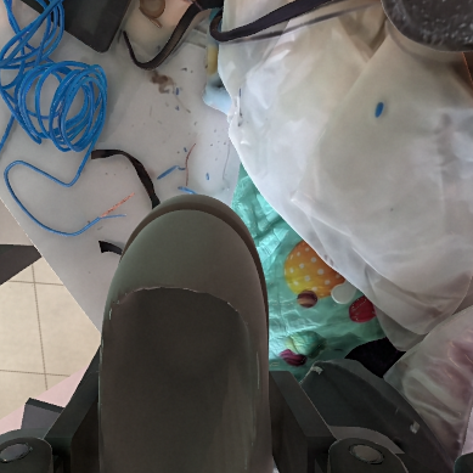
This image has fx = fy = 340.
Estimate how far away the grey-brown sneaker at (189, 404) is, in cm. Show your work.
Real size ≈ 4.0 cm
Endpoints: (98, 404), (269, 404)
Size in pixels = 269 - 98 = 171 px
Distance from the camera = focal length × real size / size in pixels = 340 × 4.0 / 171 = 8.0 cm
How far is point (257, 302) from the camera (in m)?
0.074
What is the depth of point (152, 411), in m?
0.092
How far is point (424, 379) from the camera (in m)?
0.222
